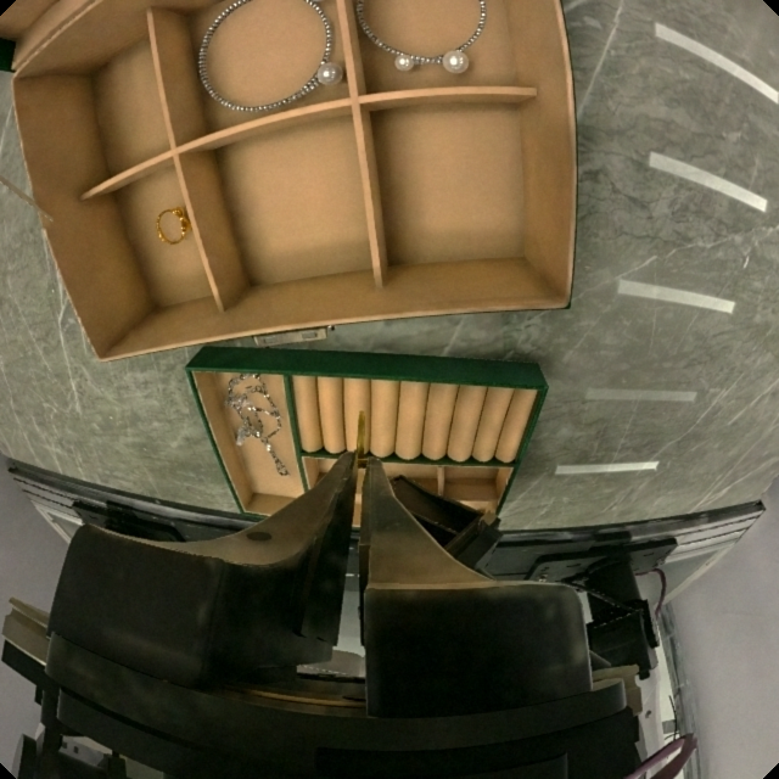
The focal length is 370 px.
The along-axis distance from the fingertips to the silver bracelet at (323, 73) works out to 9.9 cm.
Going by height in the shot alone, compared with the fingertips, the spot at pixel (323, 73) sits higher.
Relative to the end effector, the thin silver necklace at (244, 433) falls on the left.
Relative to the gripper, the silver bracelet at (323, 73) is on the left.
